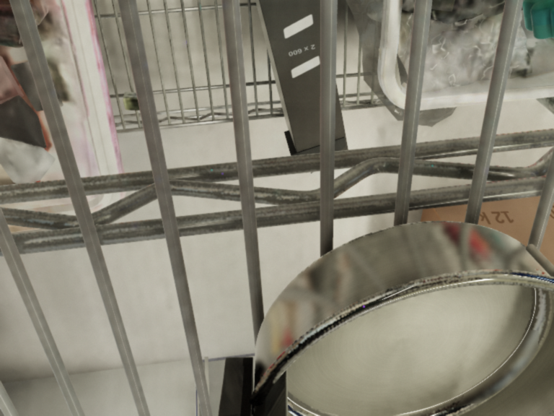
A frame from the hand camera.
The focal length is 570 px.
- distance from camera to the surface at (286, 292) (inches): 5.8
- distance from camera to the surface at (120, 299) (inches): 43.8
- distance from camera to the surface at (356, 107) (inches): 31.0
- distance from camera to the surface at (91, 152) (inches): 23.6
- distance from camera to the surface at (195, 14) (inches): 32.0
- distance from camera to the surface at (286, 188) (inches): 39.7
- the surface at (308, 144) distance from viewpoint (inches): 26.5
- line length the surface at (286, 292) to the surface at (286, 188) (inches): 34.0
